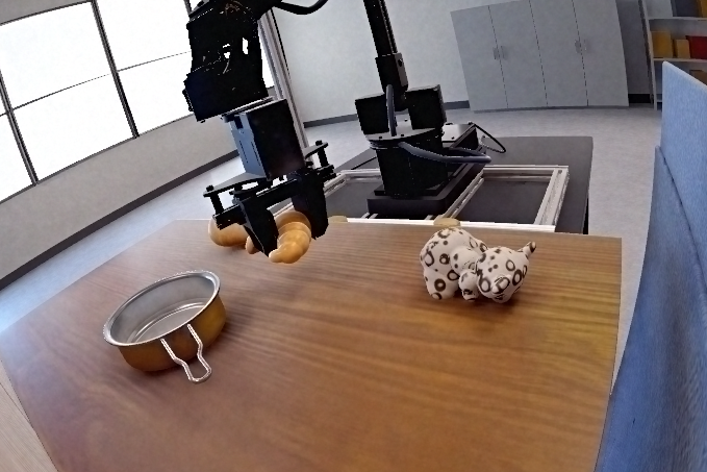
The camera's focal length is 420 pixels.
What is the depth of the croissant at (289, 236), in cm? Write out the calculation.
Real size: about 2.4 cm
Edge pixels: (278, 235), (311, 240)
Size in pixels = sqrt((311 - 278)^2 + (240 - 235)^2) = 33 px
Distance = focal length * real size / size in pixels = 420 * 2.4 / 33 = 30.5 cm
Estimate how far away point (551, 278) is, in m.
0.245
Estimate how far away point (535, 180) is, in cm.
53.5
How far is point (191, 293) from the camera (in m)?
0.344
